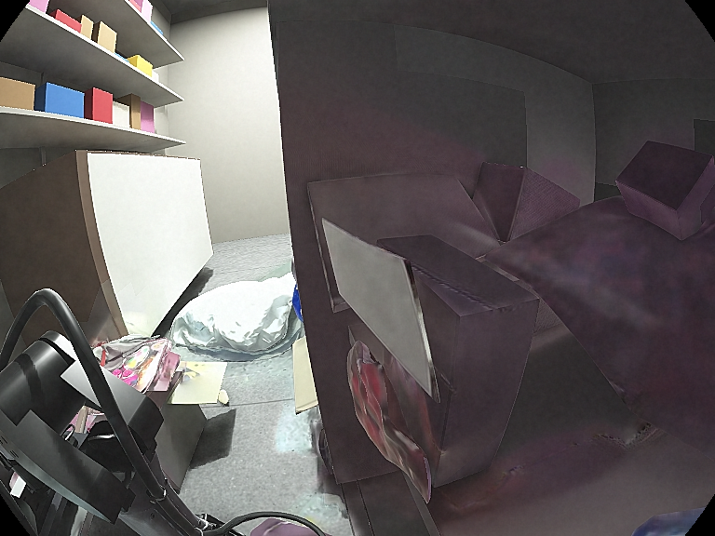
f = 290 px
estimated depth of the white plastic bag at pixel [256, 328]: 101 cm
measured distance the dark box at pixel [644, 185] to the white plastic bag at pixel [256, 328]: 109 cm
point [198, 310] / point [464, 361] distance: 118 cm
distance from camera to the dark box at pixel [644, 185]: 15 cm
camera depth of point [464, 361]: 10 cm
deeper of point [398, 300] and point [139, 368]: point [139, 368]
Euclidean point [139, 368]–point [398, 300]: 74 cm
